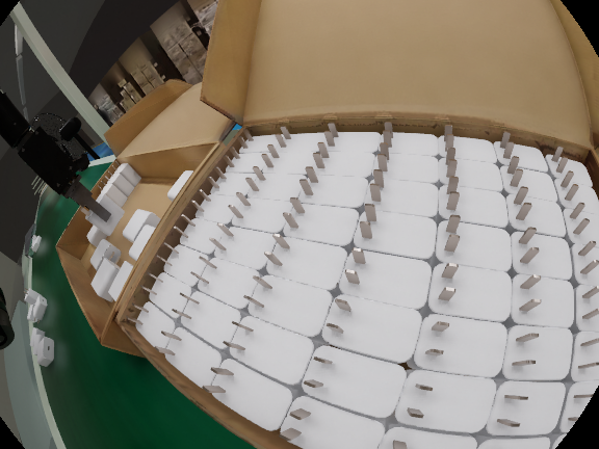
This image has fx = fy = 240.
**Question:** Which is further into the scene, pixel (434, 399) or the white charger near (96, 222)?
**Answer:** the white charger near (96, 222)

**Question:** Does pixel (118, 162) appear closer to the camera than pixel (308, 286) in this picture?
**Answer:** no

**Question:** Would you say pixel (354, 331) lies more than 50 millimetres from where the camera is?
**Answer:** yes

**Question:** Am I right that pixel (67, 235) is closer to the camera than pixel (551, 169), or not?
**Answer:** no

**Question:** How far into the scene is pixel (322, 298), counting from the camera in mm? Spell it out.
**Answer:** one hundred thirty-one millimetres

